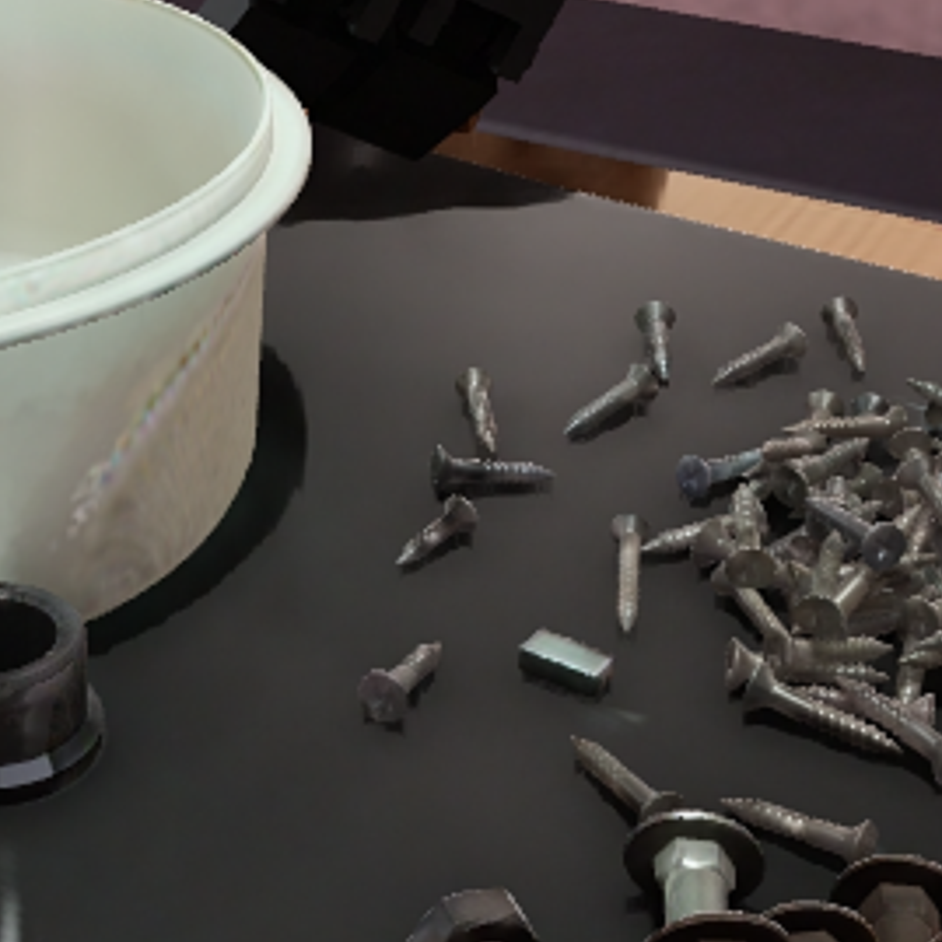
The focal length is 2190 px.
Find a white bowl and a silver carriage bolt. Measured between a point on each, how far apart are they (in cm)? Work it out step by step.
White bowl: pixel (26, 351), depth ≈ 25.9 cm
Silver carriage bolt: pixel (733, 866), depth ≈ 23.4 cm
Offset in the image plane ≈ 9.6 cm
Depth offset = 25.9 - 23.4 = 2.5 cm
Total distance = √(offset in the image plane² + depth offset²) = √(9.6² + 2.5²) = 9.9 cm
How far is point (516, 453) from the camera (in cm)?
33.1
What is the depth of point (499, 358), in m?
0.36
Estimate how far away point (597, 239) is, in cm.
40.6
